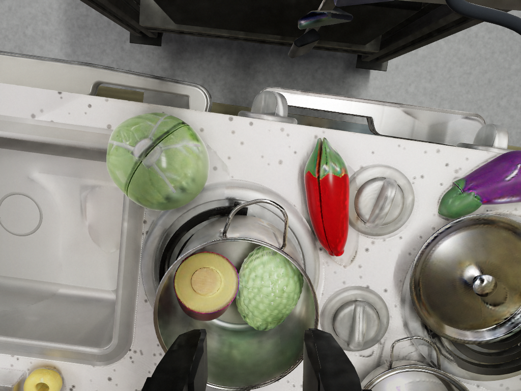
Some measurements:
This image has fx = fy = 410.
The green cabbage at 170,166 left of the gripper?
yes

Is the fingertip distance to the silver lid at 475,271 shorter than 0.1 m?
no

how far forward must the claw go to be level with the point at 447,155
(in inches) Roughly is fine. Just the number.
5

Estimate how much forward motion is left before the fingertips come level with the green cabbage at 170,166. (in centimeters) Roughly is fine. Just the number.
6

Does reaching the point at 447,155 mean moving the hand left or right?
right

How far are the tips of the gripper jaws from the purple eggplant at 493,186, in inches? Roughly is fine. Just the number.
8

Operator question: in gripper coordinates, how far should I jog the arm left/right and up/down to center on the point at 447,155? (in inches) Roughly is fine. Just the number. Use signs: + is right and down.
(5, -3)

